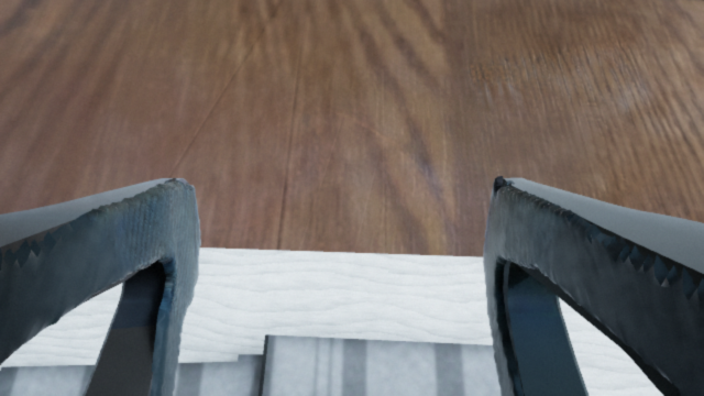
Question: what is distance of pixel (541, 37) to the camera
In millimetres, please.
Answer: Roughly 503mm

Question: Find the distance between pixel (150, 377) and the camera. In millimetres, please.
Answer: Roughly 96mm

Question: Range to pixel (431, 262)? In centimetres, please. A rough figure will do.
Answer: Roughly 27cm

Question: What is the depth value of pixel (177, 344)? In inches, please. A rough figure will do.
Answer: Roughly 4in

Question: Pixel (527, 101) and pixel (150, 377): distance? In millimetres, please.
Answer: Roughly 393mm

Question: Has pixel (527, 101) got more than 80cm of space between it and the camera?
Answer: No

